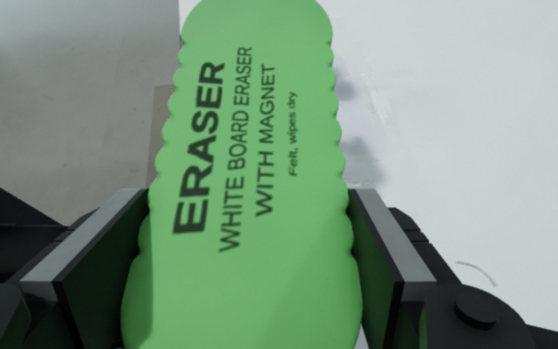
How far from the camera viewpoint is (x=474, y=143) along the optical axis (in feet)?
1.188

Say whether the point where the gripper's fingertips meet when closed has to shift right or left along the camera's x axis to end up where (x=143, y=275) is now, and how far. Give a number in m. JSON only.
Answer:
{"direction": "left", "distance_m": 0.023}

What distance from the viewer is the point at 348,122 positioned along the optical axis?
1.255 ft

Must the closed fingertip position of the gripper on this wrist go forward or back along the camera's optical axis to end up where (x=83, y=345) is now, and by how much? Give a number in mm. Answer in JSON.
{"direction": "back", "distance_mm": 30}

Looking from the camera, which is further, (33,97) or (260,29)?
(33,97)

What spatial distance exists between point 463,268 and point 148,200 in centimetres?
30.5

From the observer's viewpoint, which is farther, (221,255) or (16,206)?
(16,206)

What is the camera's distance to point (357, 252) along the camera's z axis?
0.071 meters

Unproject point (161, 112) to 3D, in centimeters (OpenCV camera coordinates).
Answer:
(-52.3, -27.8, 139.3)

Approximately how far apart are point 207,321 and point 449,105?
0.418 meters

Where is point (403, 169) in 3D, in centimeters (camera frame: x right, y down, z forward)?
(13.8, -0.5, 34.6)

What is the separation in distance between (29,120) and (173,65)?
2.228ft

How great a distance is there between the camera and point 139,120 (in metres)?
1.369

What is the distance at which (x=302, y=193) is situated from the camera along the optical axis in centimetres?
8.0

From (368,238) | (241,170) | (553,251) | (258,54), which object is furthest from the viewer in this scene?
(553,251)

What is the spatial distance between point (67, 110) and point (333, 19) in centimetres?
139.2

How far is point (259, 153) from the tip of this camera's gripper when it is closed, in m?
0.020

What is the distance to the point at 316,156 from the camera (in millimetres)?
85

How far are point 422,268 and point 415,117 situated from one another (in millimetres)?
373

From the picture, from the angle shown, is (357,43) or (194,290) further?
(357,43)

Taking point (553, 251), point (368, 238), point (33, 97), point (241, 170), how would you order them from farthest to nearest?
point (33, 97)
point (553, 251)
point (241, 170)
point (368, 238)

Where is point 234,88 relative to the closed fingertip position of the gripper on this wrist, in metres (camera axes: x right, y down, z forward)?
(-0.006, -0.041, 0.014)

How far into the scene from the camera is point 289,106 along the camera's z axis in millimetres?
94

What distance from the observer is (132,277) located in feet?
0.229

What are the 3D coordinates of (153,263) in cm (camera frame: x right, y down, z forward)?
(-2.9, 2.0, 7.1)

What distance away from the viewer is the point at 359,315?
0.065 metres
